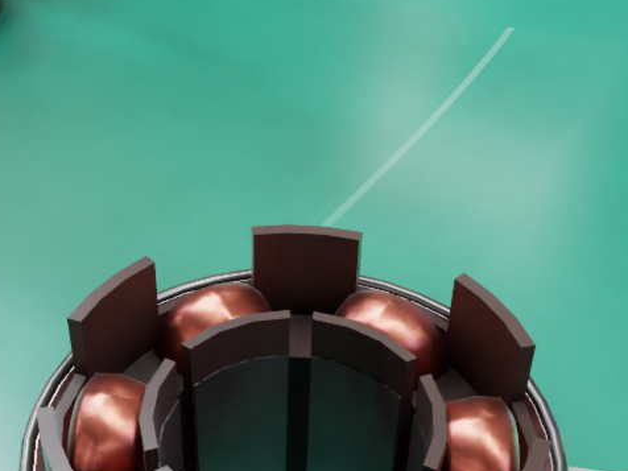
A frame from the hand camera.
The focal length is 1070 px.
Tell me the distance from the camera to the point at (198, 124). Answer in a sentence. It's about 234 millimeters away.
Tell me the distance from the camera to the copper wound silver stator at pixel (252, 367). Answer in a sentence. It's about 100 millimeters away.
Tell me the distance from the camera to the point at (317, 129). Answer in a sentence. It's about 233 millimeters away.
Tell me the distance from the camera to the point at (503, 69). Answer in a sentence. It's about 256 millimeters away.
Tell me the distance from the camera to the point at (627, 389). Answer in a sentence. It's about 173 millimeters away.
